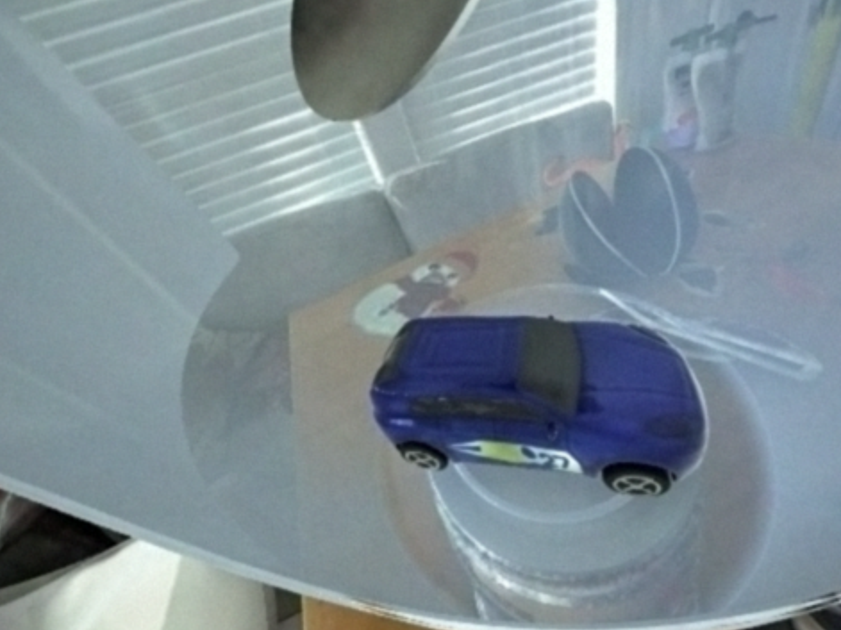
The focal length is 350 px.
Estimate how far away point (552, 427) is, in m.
0.06
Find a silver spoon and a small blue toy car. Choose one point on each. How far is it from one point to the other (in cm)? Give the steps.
Silver spoon: at (393, 2), depth: about 4.5 cm
Small blue toy car: at (645, 429), depth: about 5.9 cm
Gap across the image: about 7.4 cm
Depth gap = 5.9 - 4.5 = 1.4 cm
Distance = sqrt(gap across the image^2 + depth gap^2) = sqrt(7.4^2 + 1.4^2) = 7.5 cm
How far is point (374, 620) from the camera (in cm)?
15.9
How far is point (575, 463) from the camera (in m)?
0.06
